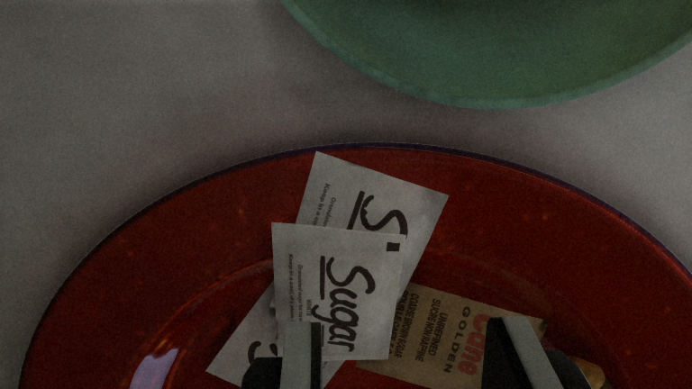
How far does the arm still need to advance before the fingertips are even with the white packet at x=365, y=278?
7.8 cm
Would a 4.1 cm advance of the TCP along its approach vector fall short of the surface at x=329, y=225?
yes
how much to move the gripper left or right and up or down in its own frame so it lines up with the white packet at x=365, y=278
left by 0.5 cm, then down by 2.7 cm
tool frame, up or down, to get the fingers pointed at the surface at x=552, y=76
up
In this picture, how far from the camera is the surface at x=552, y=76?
15.1 cm
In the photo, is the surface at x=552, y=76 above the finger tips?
yes
